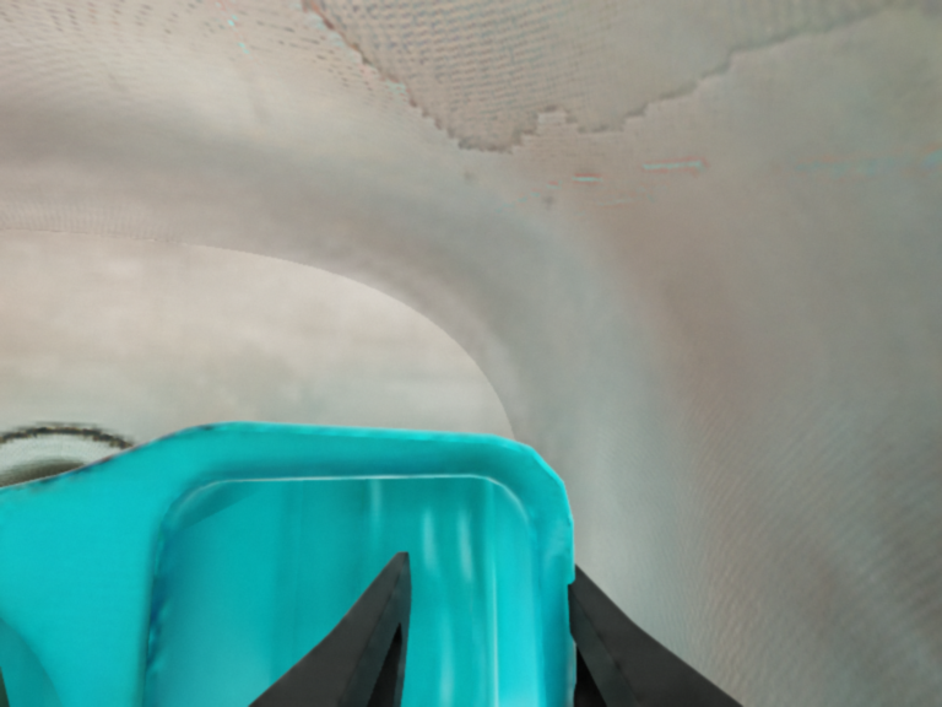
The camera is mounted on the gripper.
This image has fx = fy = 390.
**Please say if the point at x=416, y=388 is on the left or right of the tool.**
Left

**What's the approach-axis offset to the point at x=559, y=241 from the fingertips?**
0.042 metres

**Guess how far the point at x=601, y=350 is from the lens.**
0.125 metres

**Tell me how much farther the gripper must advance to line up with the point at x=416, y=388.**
0.047 metres

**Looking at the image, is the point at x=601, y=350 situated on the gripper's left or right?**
Right

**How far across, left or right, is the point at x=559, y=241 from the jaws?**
Right by 0.025 metres

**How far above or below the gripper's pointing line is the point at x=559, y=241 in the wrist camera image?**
Up by 0.080 metres

